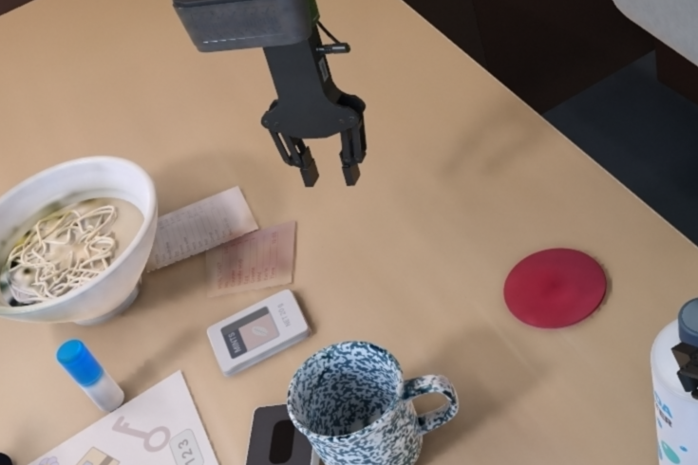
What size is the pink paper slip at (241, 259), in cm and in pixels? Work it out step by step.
Actual size: about 9.4 cm
Endpoints: (206, 266), (293, 251)
Size in the image = sqrt((293 - 206)^2 + (266 - 251)^2) = 88 px
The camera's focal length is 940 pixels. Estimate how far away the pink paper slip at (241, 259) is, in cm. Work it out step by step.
Depth = focal length * actual size / size in the image = 940 * 9.4 / 88 = 100.4 cm
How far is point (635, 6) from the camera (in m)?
0.675
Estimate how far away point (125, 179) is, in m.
0.960
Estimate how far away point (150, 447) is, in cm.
82.9
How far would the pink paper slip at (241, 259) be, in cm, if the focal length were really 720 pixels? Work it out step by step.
Depth = focal length * actual size / size in the image = 720 * 9.4 / 88 = 76.9 cm
